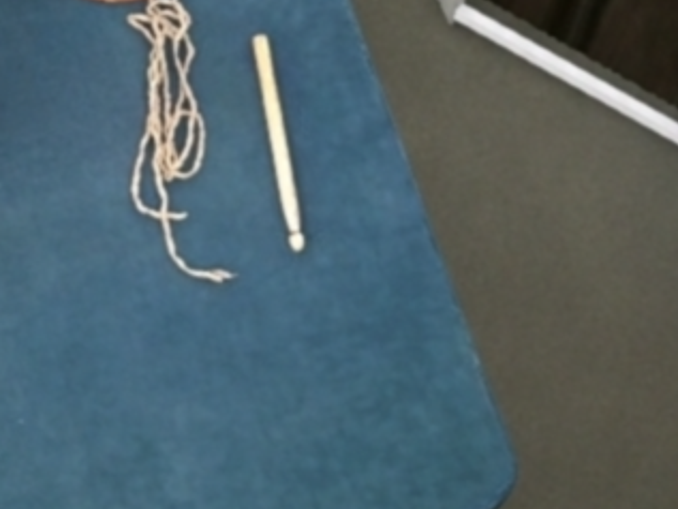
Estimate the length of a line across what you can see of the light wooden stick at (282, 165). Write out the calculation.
True size ≈ 23.8 cm
Opposite edges: (259, 34), (298, 252)
Size in the image = √((298 − 259)² + (252 − 34)²) = 221 px
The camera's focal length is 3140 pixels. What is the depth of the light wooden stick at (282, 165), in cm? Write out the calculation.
Distance = focal length × true size ÷ size in the image = 3140 × 23.8 ÷ 221 = 338.2 cm
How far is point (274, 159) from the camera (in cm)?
322.6
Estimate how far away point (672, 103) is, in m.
3.905
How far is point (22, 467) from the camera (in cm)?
312.4
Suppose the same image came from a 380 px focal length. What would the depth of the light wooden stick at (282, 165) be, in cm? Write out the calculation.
Distance = focal length × true size ÷ size in the image = 380 × 23.8 ÷ 221 = 40.9 cm
